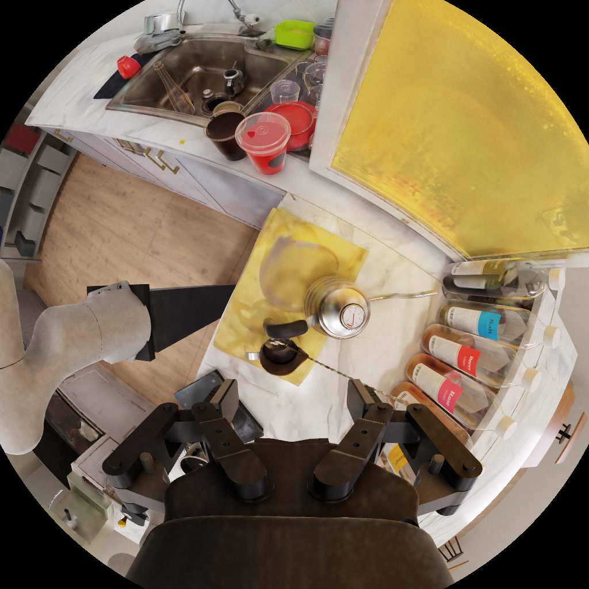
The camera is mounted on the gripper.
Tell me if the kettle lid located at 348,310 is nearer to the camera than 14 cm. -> nope
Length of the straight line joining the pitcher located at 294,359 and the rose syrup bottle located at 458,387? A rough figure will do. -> The distance is about 31 cm.
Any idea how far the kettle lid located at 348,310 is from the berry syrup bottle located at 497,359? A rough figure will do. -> Somewhere around 24 cm.
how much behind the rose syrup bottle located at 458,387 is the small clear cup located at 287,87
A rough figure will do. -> Depth difference is 8 cm.
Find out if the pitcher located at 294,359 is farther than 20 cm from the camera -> yep
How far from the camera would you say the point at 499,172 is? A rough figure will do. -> 16 cm.
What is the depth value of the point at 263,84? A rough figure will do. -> 55 cm, roughly.
